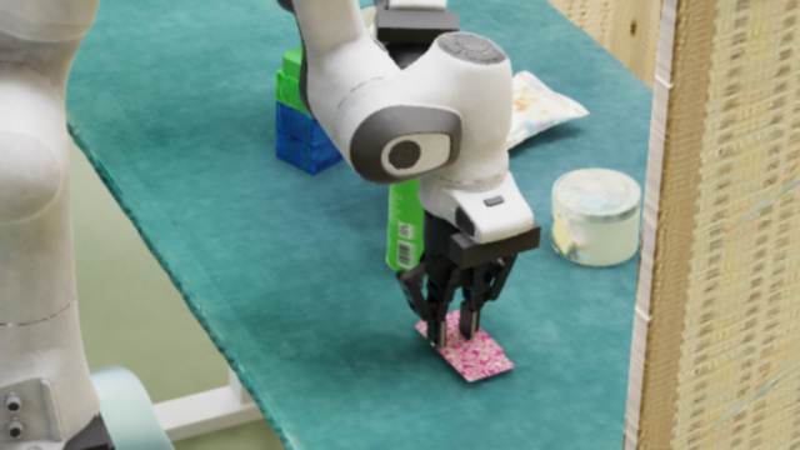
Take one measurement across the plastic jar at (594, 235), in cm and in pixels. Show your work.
Actual span ~ 10.0 cm
Edges: (550, 233), (638, 238)
Span in the image = sqrt((638 - 550)**2 + (238 - 233)**2) = 88 px
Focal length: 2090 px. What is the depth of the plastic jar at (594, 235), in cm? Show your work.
Distance = focal length * actual span / span in the image = 2090 * 10.0 / 88 = 237.5 cm
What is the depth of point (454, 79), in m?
1.981
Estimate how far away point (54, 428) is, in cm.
199.9
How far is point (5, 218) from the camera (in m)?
1.810
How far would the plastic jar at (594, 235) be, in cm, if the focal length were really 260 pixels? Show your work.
Distance = focal length * actual span / span in the image = 260 * 10.0 / 88 = 29.5 cm
